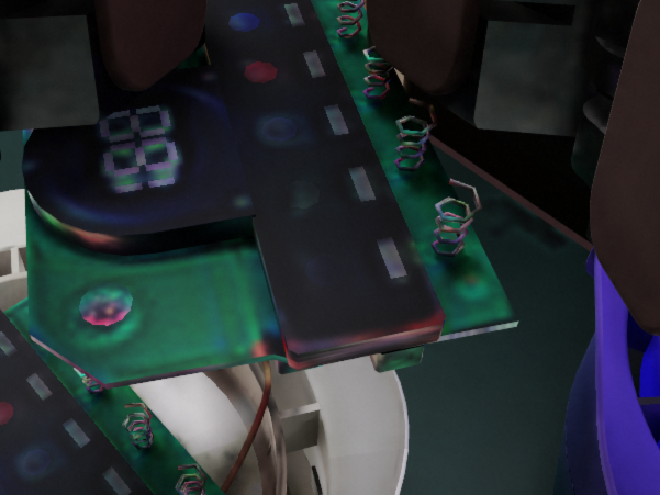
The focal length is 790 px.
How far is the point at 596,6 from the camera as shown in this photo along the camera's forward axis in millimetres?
100

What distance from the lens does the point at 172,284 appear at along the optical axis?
0.11 m

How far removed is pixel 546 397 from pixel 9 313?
18.4cm

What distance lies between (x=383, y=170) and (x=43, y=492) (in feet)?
0.30

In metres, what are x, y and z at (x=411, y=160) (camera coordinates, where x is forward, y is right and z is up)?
(0.131, 0.013, 0.014)

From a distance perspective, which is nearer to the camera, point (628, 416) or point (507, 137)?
point (628, 416)

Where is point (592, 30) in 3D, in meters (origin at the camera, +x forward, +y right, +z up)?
(0.101, 0.033, 0.027)

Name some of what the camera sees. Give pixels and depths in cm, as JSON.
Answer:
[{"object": "circuit board", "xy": [205, 236], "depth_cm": 11.7}]

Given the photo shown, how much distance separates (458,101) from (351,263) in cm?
2.8

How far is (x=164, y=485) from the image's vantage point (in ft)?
0.52

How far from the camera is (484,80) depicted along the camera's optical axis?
0.357 ft

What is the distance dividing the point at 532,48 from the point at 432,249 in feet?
0.10

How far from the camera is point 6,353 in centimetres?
17.4

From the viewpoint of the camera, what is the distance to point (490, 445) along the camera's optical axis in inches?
10.60

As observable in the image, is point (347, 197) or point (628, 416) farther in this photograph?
point (628, 416)

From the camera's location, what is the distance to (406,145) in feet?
0.41

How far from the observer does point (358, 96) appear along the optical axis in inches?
5.54

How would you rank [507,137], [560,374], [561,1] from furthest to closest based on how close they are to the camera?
[507,137]
[560,374]
[561,1]
